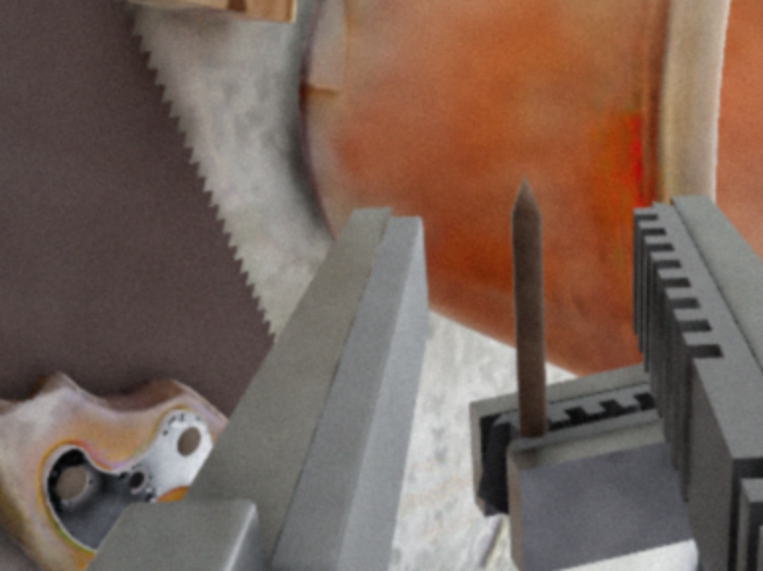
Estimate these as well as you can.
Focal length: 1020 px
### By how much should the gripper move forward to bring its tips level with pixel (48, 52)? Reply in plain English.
Approximately 232 millimeters.

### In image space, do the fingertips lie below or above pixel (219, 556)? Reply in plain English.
The fingertips appear above pixel (219, 556) in the photo.

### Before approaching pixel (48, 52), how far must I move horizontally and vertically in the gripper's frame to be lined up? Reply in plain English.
Move 147 millimeters left and 15 millimeters down.

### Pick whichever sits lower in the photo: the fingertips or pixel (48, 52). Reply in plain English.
In the photo, the fingertips appear lower than pixel (48, 52).

